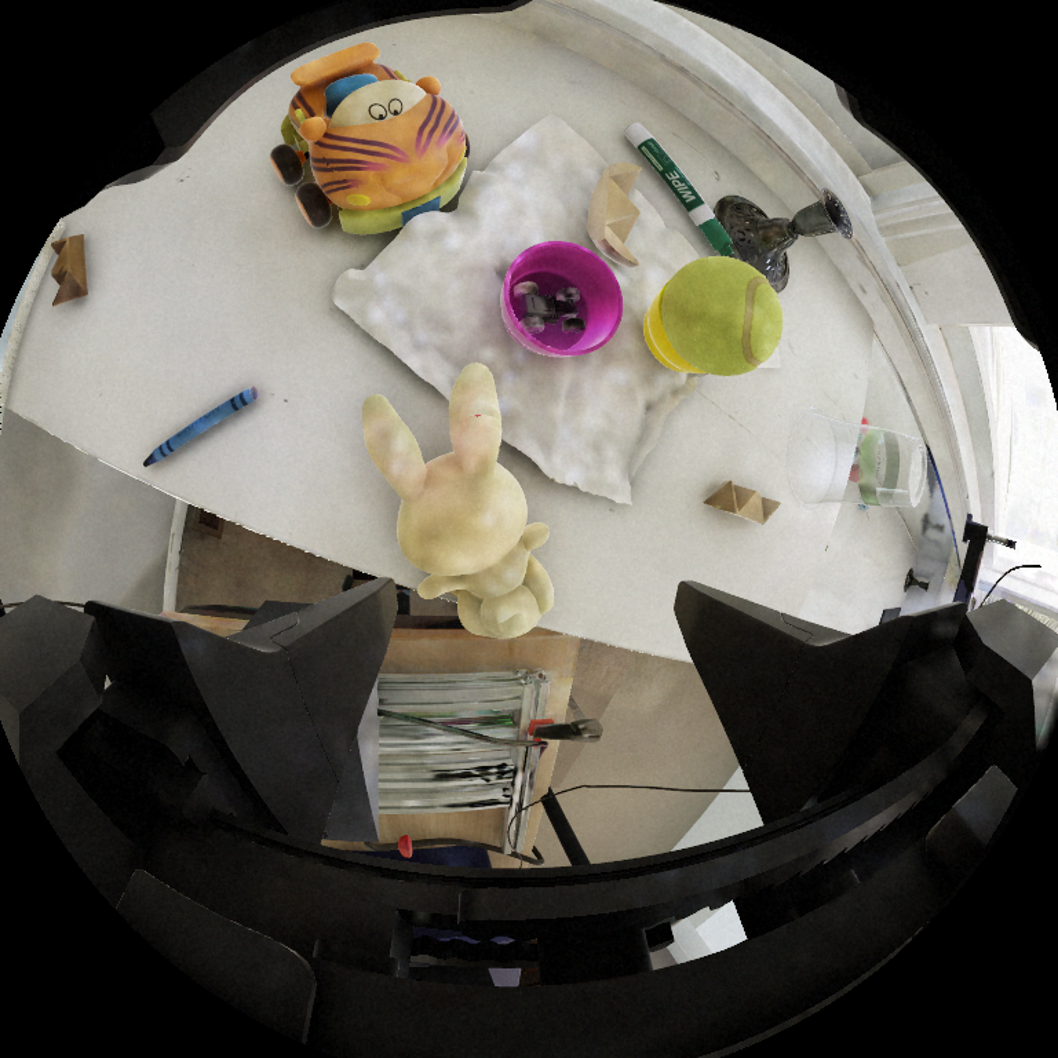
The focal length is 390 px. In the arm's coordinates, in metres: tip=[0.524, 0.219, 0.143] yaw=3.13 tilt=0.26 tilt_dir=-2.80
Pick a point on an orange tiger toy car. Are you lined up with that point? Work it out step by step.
Orange tiger toy car: pixel (372, 146)
Going straight down, the gripper lands at: (495, 545)
Gap right in the image: about -0.065 m
Gap up in the image: about 0.182 m
Image right, in the arm's axes = (cos(yaw), sin(yaw)) = (cos(3.13), sin(3.13)) = (-1.000, 0.012)
Image up, in the arm's axes = (-sin(yaw), cos(yaw)) = (-0.012, -1.000)
Move = gap right * image right + gap up * image up = -0.065 * (-1.000, 0.012) + 0.182 * (-0.012, -1.000) = (0.063, -0.183) m
New position = tip + move = (0.524, 0.219) + (0.063, -0.183) = (0.587, 0.036) m
Length of the move = sqrt(0.063^2 + (-0.183)^2) = 0.194 m
Lined up (within 0.02 m)? 0.194 >= 0.02, so no
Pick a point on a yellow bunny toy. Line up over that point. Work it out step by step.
Yellow bunny toy: pixel (502, 579)
Going straight down, the gripper lands at: (495, 545)
Gap right in the image: about 0.004 m
Gap up in the image: about -0.018 m
Image right, in the arm's axes = (cos(yaw), sin(yaw)) = (cos(3.13), sin(3.13)) = (-1.000, 0.012)
Image up, in the arm's axes = (-sin(yaw), cos(yaw)) = (-0.012, -1.000)
Move = gap right * image right + gap up * image up = 0.004 * (-1.000, 0.012) + (-0.018) * (-0.012, -1.000) = (-0.004, 0.018) m
New position = tip + move = (0.524, 0.219) + (-0.004, 0.018) = (0.520, 0.237) m
Length of the move = sqrt((-0.004)^2 + 0.018^2) = 0.018 m
Lined up to begin with (within 0.02 m)? 0.018 < 0.02, so yes
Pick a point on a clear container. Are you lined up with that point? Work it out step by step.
Clear container: pixel (817, 478)
Going straight down, the gripper lands at: (495, 545)
Gap right in the image: about 0.266 m
Gap up in the image: about 0.036 m
Image right, in the arm's axes = (cos(yaw), sin(yaw)) = (cos(3.13), sin(3.13)) = (-1.000, 0.012)
Image up, in the arm's axes = (-sin(yaw), cos(yaw)) = (-0.012, -1.000)
Move = gap right * image right + gap up * image up = 0.266 * (-1.000, 0.012) + 0.036 * (-0.012, -1.000) = (-0.266, -0.033) m
New position = tip + move = (0.524, 0.219) + (-0.266, -0.033) = (0.258, 0.186) m
Length of the move = sqrt((-0.266)^2 + (-0.033)^2) = 0.268 m
Lined up (within 0.02 m)? 0.268 >= 0.02, so no
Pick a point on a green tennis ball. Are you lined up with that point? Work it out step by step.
Green tennis ball: pixel (696, 310)
Going straight down, the gripper lands at: (495, 545)
Gap right in the image: about 0.080 m
Gap up in the image: about 0.108 m
Image right, in the arm's axes = (cos(yaw), sin(yaw)) = (cos(3.13), sin(3.13)) = (-1.000, 0.012)
Image up, in the arm's axes = (-sin(yaw), cos(yaw)) = (-0.012, -1.000)
Move = gap right * image right + gap up * image up = 0.080 * (-1.000, 0.012) + 0.108 * (-0.012, -1.000) = (-0.081, -0.107) m
New position = tip + move = (0.524, 0.219) + (-0.081, -0.107) = (0.443, 0.112) m
Length of the move = sqrt((-0.081)^2 + (-0.107)^2) = 0.134 m
Lined up (within 0.02 m)? 0.134 >= 0.02, so no
